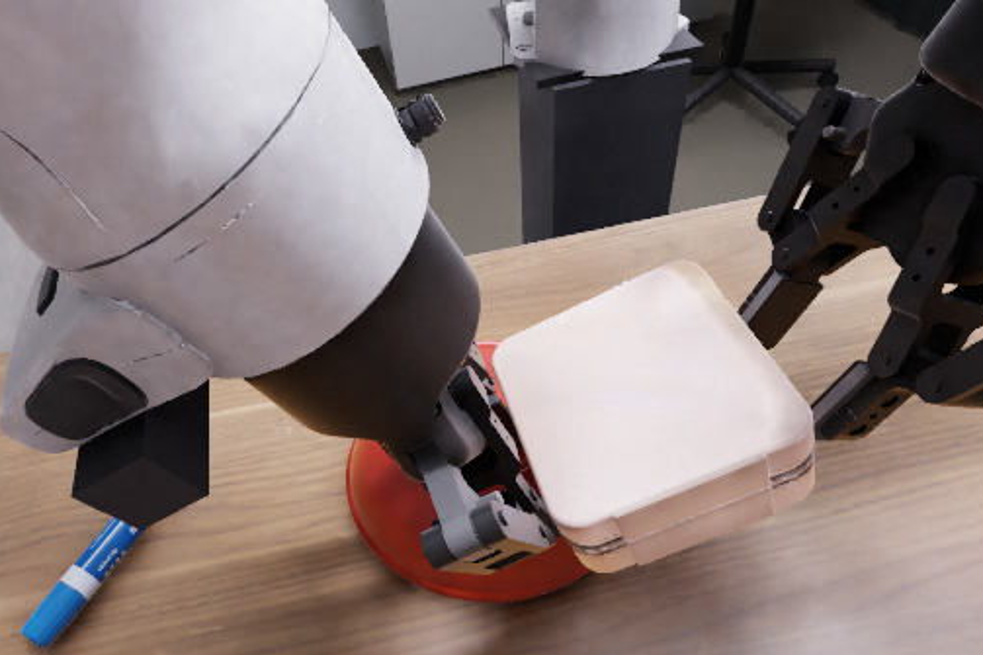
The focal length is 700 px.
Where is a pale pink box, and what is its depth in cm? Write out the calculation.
Pixel: (630, 409)
Edge pixels: (601, 295), (714, 537)
Size in pixels = sqrt((714 - 601)**2 + (537 - 295)**2) = 267 px
Physical size ~ 10.7 cm
Distance from the camera = focal length * physical size / size in pixels = 700 * 10.7 / 267 = 28.1 cm
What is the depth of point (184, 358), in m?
0.16
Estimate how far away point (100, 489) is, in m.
0.18
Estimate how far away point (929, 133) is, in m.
0.23
